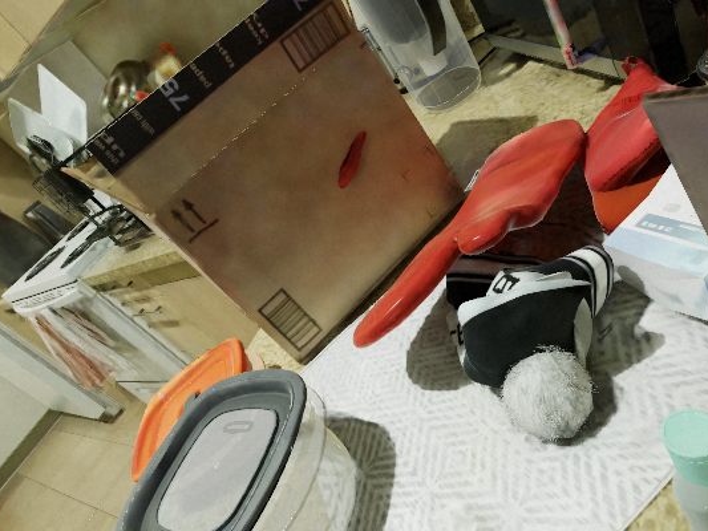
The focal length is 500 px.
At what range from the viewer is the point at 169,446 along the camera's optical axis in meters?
0.467

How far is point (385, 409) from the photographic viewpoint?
0.477 meters

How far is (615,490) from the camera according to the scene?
0.311 metres

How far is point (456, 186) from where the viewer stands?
2.159ft

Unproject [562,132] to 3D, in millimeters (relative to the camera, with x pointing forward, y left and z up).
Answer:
(561, -236, 151)

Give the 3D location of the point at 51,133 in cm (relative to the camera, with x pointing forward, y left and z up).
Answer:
(149.2, 87.7, 38.4)

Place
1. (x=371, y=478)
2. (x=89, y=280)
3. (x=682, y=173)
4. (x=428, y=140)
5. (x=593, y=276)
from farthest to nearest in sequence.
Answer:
1. (x=89, y=280)
2. (x=428, y=140)
3. (x=371, y=478)
4. (x=593, y=276)
5. (x=682, y=173)

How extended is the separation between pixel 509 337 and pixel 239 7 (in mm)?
1460

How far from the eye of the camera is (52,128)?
4.822 feet

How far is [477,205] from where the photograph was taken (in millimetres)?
547

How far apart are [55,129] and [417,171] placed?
1229 millimetres

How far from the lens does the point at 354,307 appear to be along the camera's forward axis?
629 millimetres

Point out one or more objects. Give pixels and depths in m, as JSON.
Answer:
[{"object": "clear water pitcher", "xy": [416, 45], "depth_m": 0.849}, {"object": "brown cardboard box", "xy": [295, 102], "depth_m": 0.548}]

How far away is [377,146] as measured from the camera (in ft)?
1.970

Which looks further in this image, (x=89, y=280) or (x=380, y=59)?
(x=89, y=280)

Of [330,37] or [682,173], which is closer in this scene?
[682,173]

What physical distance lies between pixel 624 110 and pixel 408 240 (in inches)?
11.06

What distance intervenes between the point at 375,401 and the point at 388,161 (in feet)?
0.939
